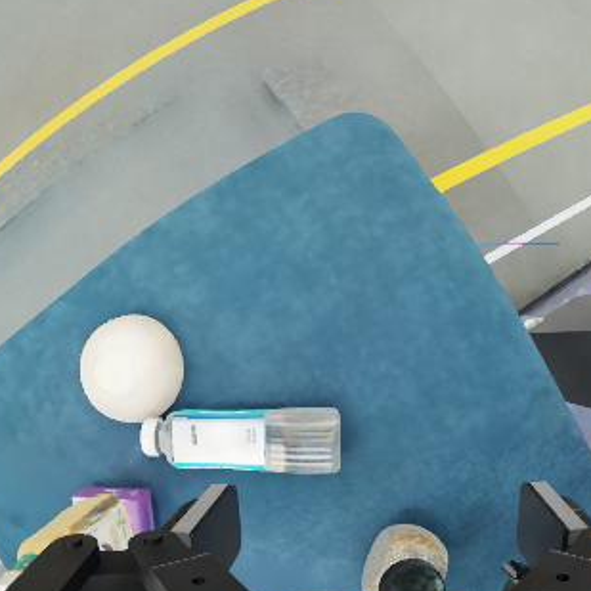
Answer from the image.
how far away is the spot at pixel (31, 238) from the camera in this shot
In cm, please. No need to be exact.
131 centimetres
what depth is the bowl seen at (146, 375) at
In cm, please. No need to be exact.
47 centimetres
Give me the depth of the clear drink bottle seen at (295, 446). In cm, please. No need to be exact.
45 centimetres
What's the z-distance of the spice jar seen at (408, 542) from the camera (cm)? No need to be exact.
43 centimetres
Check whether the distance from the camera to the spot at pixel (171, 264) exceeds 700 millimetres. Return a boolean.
false
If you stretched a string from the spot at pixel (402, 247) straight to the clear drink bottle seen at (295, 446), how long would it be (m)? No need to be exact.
0.23 metres
